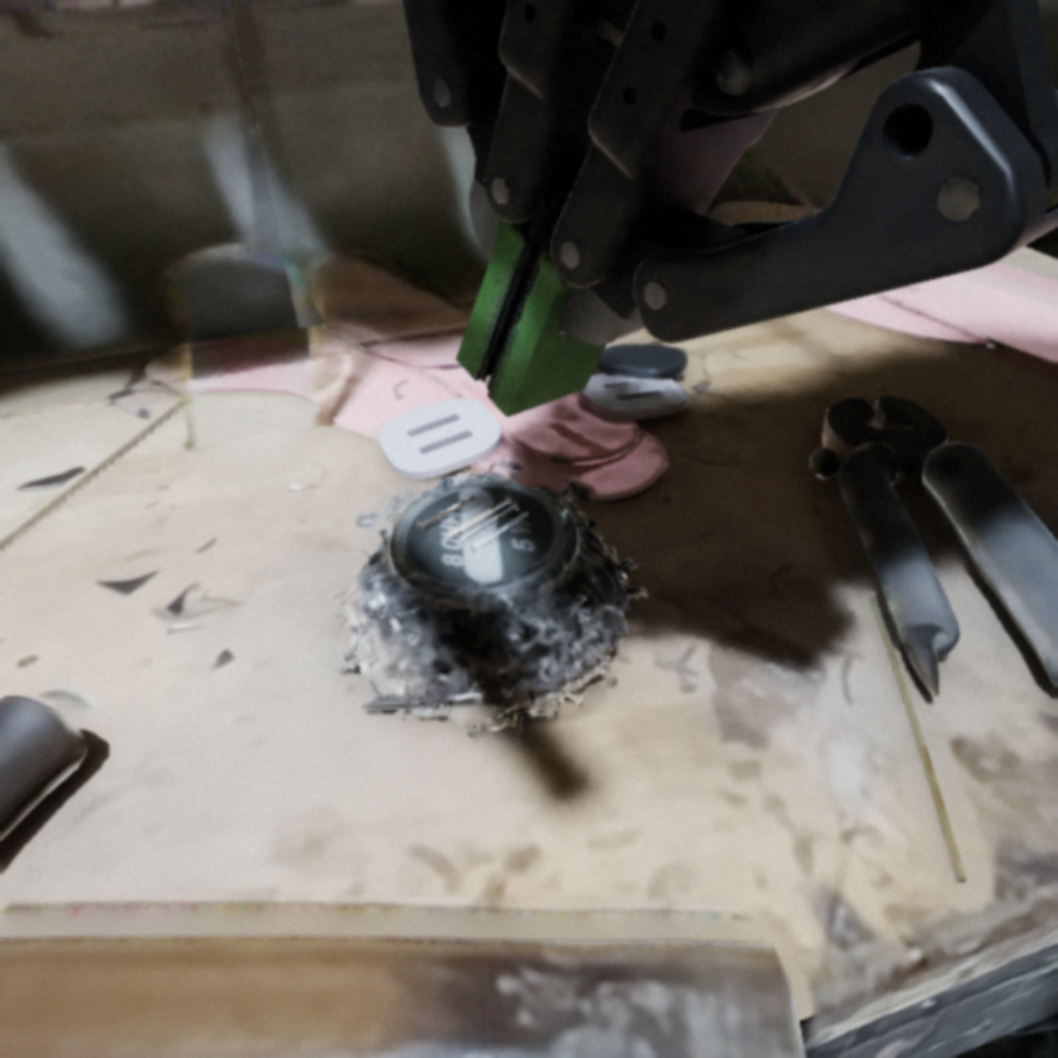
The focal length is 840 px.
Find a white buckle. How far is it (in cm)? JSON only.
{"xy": [414, 437], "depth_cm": 33.2}
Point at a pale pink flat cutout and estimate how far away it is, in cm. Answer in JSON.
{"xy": [386, 397], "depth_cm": 36.9}
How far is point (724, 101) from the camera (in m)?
0.116
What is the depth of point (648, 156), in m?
0.122
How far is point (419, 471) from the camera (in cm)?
31.7
